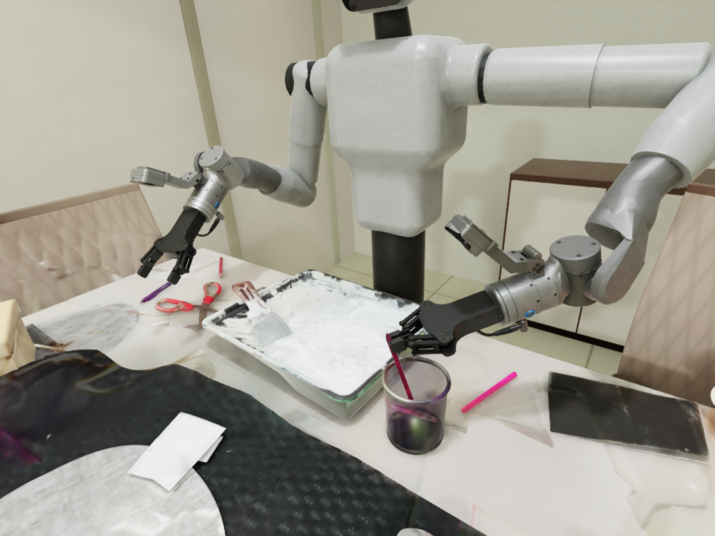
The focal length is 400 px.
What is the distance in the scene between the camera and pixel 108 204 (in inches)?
48.92

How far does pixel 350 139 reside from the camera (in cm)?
82.8

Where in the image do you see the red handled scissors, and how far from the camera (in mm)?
(203, 314), 904 mm

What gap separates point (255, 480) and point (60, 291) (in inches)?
37.19

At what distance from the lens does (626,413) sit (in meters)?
0.585

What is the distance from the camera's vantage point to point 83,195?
119.1 cm

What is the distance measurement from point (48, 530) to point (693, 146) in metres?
0.891

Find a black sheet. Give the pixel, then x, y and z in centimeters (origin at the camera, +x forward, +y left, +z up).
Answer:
(667, 417), at (57.1, -44.0, -21.1)

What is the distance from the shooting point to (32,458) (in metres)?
0.572

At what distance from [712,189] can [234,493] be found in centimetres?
118.0

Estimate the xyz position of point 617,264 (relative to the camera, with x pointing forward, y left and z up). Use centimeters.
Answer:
(47.1, -30.4, 0.4)

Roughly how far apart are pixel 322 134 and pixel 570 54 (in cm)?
57.7

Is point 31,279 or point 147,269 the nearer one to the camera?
point 147,269

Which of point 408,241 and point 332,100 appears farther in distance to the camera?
point 408,241

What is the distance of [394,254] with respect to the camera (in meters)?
0.924

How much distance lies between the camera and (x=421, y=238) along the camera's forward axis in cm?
93.1

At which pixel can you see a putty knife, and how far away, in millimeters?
(276,329), 768 millimeters

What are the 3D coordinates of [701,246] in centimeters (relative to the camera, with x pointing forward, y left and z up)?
(96.4, -82.3, 5.1)

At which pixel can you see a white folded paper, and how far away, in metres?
(194, 437), 0.567 metres

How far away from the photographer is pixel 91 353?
0.691 m

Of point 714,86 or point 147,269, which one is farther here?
point 147,269
